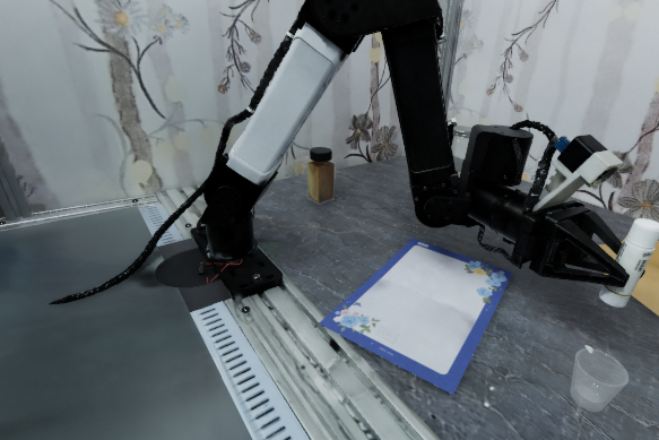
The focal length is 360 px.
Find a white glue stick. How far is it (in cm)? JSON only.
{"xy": [638, 247], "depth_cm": 34.2}
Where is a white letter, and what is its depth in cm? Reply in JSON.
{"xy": [407, 327], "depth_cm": 44.1}
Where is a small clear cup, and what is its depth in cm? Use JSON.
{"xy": [592, 373], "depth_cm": 37.4}
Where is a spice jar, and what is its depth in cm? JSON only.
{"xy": [318, 193], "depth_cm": 73.1}
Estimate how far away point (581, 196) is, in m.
0.903
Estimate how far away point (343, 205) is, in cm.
75.0
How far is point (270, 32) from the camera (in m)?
0.775
